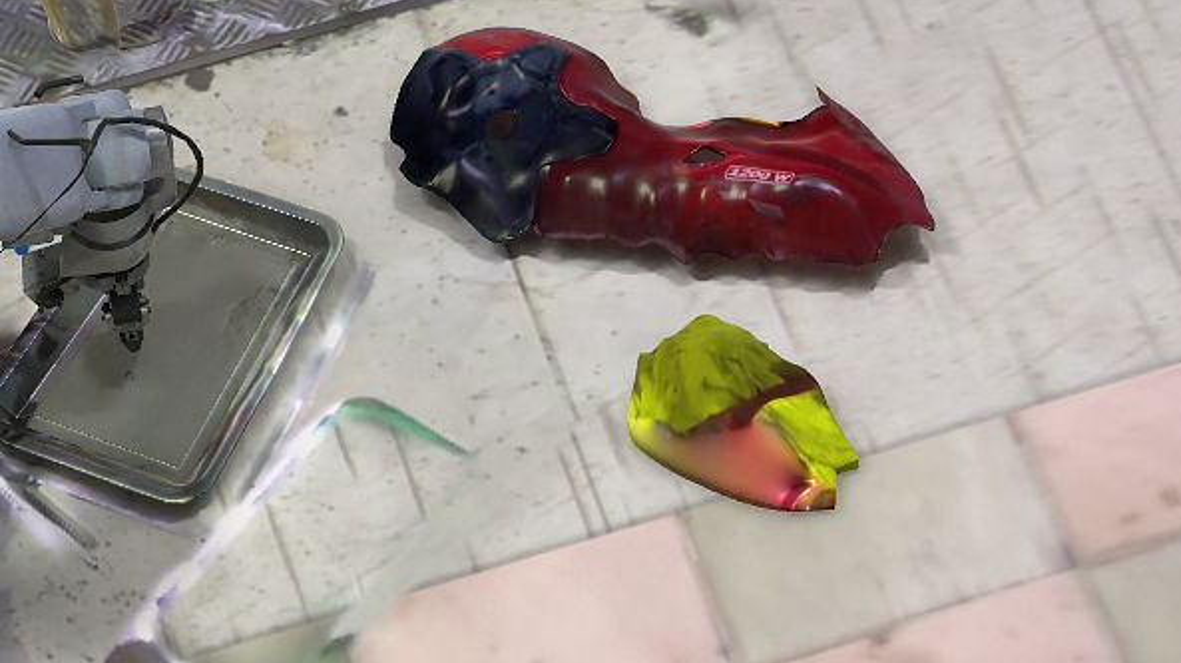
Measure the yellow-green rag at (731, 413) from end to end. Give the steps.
Actual span ≈ 19.9 cm
Edge pixels: (637, 360), (836, 473)
Span in the image = sqrt((836 - 637)^2 + (473 - 360)^2) = 229 px
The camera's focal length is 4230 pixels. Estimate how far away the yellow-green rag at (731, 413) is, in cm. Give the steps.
Distance from the camera = focal length * actual span / span in the image = 4230 * 19.9 / 229 = 367.6 cm
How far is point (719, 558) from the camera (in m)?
3.617
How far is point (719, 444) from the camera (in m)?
3.639
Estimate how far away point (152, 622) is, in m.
3.578
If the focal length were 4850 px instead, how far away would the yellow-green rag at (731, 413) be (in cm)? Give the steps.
Distance from the camera = focal length * actual span / span in the image = 4850 * 19.9 / 229 = 421.5 cm
